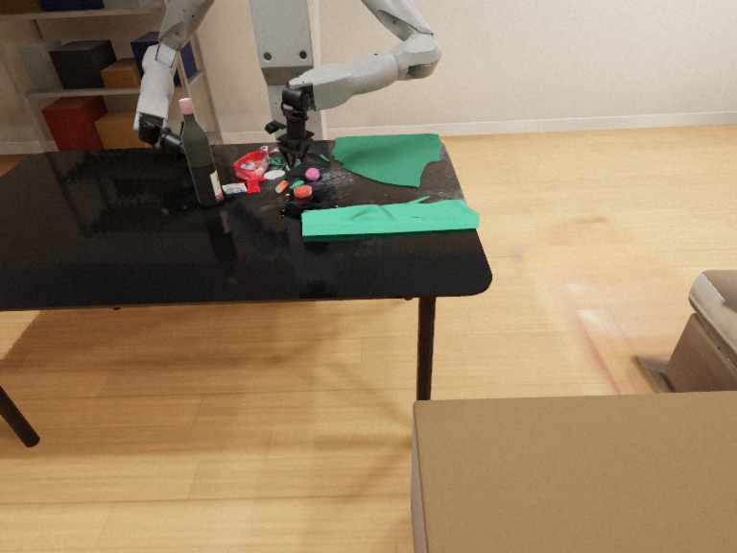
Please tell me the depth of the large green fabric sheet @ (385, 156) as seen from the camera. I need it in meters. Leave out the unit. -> 1.62
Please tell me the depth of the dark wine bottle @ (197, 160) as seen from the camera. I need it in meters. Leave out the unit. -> 1.32
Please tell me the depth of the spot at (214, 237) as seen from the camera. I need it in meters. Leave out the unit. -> 1.27
